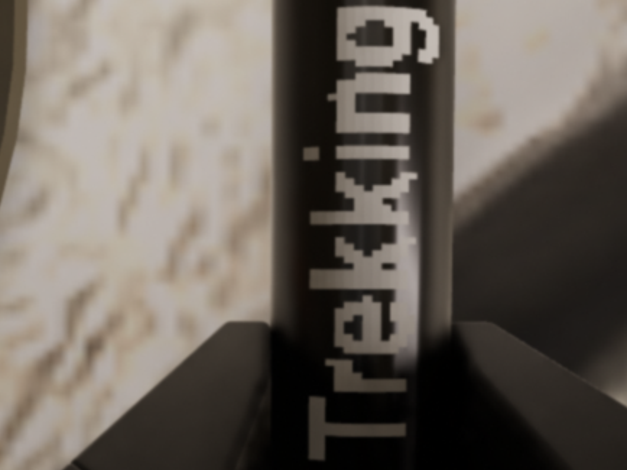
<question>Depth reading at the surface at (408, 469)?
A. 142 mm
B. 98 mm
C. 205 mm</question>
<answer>B. 98 mm</answer>
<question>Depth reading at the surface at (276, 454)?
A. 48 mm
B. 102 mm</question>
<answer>B. 102 mm</answer>
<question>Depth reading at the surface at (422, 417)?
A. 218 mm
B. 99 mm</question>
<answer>B. 99 mm</answer>
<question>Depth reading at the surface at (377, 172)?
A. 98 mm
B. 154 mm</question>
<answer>A. 98 mm</answer>
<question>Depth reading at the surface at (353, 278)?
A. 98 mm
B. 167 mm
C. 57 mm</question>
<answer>A. 98 mm</answer>
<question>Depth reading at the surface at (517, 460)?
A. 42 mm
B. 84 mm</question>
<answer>B. 84 mm</answer>
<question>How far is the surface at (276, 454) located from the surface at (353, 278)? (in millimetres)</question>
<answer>17 mm</answer>
